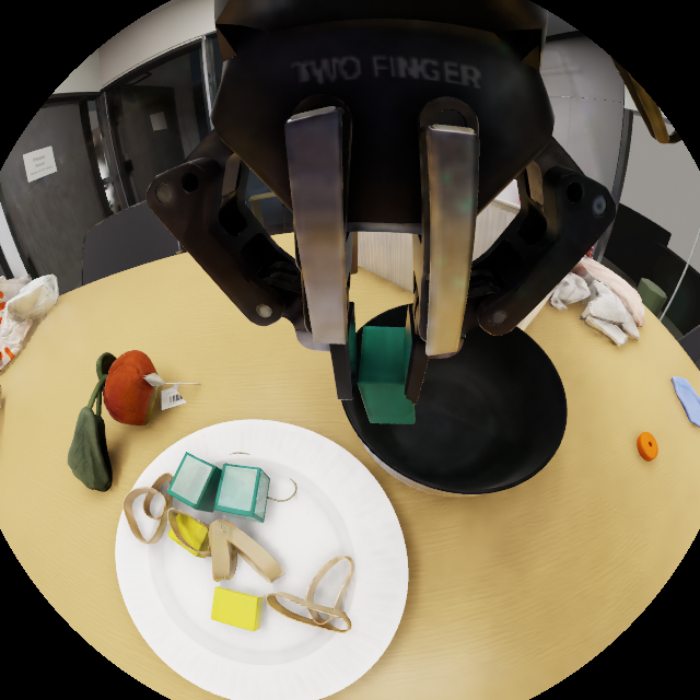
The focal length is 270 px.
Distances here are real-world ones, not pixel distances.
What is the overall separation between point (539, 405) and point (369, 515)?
15.6 centimetres

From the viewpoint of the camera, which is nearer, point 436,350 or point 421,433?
point 436,350

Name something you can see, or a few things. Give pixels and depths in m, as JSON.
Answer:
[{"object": "teal block", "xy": [376, 351], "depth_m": 0.115}, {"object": "yellow block", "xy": [248, 609], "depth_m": 0.107}, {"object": "round red plush toy", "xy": [124, 373], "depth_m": 0.191}]

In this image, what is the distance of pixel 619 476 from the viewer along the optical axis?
15.0 cm

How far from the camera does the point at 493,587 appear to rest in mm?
118

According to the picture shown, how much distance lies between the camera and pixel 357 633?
9.6 centimetres

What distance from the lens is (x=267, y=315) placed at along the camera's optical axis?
0.266ft

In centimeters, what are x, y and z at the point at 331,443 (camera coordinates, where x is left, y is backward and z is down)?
(1.3, -19.1, 6.9)

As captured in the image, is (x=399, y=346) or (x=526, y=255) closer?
(x=526, y=255)

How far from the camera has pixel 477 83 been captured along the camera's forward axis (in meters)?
0.032

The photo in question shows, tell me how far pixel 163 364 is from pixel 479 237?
393 mm

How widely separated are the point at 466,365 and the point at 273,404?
18.9 centimetres

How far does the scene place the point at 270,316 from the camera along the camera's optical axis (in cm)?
8.2

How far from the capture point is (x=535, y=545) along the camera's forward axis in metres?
0.133

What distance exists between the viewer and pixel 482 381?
0.780 ft

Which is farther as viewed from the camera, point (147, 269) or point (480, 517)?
point (147, 269)

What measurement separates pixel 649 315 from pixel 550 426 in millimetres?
571

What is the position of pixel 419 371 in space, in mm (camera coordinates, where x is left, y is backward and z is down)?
(-25, -96, 8)
